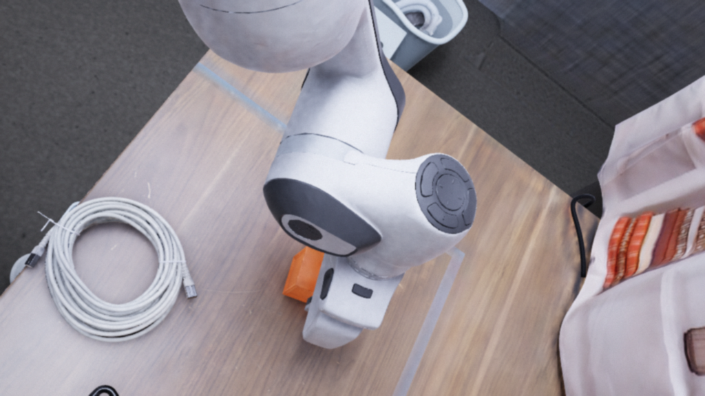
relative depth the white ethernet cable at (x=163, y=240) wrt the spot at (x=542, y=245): -25.8 cm.
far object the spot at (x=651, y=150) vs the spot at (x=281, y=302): The spot at (x=651, y=150).
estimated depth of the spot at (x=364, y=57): 54.4 cm.
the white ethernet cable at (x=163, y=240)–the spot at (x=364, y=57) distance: 36.6 cm.
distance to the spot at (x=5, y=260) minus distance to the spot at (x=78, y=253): 75.8 cm.
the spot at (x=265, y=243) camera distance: 84.6 cm.
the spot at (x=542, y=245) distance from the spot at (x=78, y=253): 67.5 cm.
